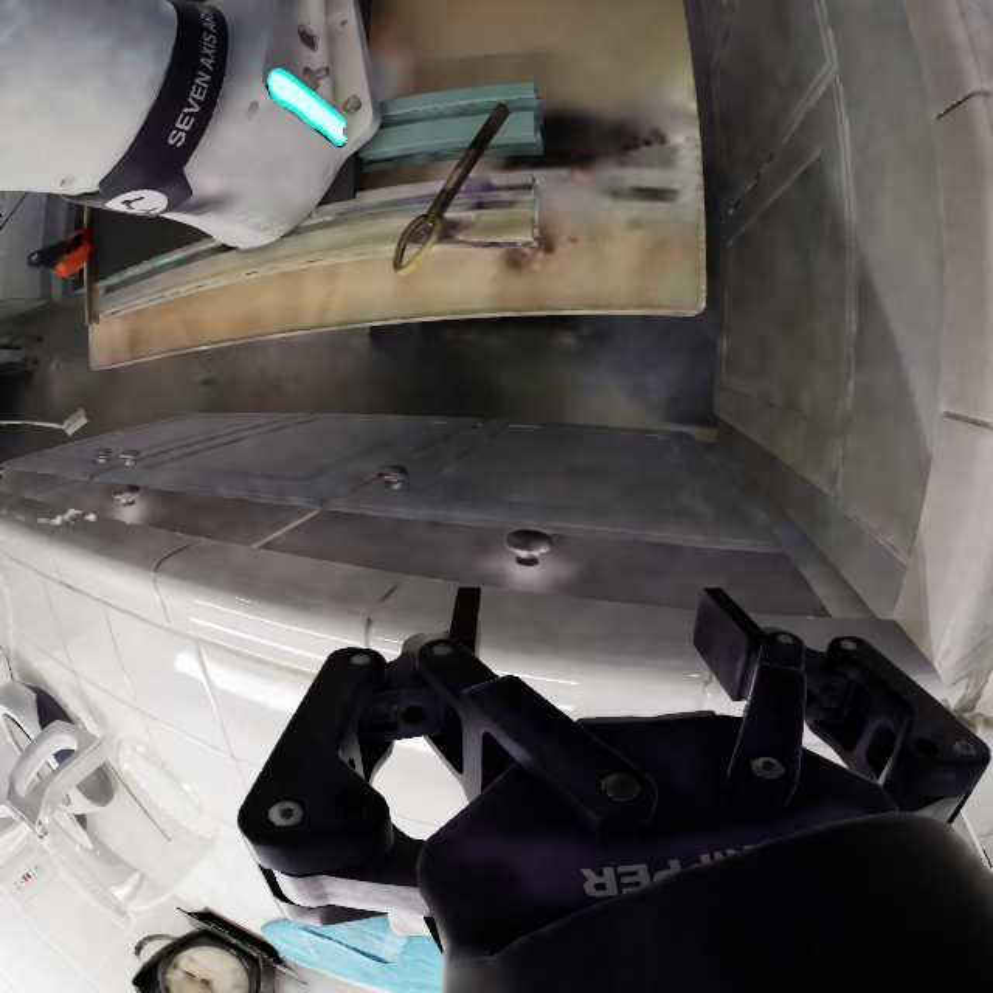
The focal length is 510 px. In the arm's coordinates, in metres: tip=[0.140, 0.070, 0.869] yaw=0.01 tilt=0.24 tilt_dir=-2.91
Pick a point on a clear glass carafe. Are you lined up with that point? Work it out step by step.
Clear glass carafe: pixel (89, 801)
Spot straight below the gripper: (616, 393)
Gap right in the image ≈ -0.331 m
Gap up in the image ≈ -0.215 m
Image right, in the arm's axes = (cos(yaw), sin(yaw)) = (cos(0.01), sin(0.01)) = (1.000, 0.010)
Image up, in the arm's axes = (-sin(yaw), cos(yaw)) = (-0.010, 1.000)
Move = gap right × image right + gap up × image up = -0.331 × (1.000, 0.010) + (-0.215) × (-0.010, 1.000) = (-0.329, -0.218) m
Goal = tip + move = (0.140, 0.070) + (-0.329, -0.218) = (-0.189, -0.148) m
Length of the move = √((-0.329)² + (-0.218)²) = 0.395 m
Lined up (within 0.02 m)? 0.395 ≥ 0.02, so no
